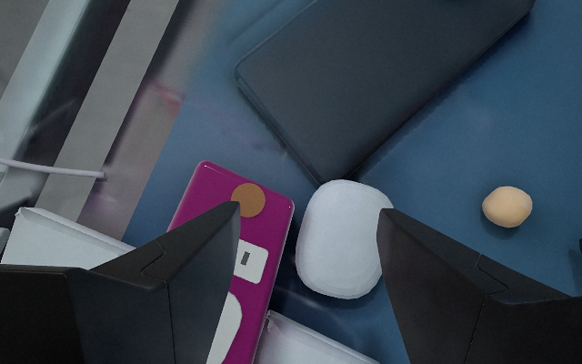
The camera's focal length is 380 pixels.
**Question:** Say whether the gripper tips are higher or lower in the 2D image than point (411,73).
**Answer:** Lower

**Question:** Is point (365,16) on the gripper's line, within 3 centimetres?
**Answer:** No

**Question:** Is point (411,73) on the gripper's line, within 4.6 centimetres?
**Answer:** No

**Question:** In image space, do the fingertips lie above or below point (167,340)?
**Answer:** Above

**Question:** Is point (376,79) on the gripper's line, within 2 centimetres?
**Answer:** No

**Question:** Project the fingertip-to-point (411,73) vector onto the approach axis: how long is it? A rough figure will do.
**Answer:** 12 centimetres

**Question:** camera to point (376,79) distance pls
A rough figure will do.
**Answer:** 21 centimetres

